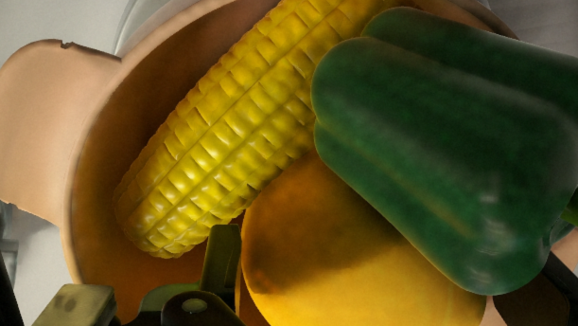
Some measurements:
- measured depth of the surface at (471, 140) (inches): 5
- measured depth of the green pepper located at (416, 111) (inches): 5
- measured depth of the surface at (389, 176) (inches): 5
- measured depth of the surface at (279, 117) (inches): 6
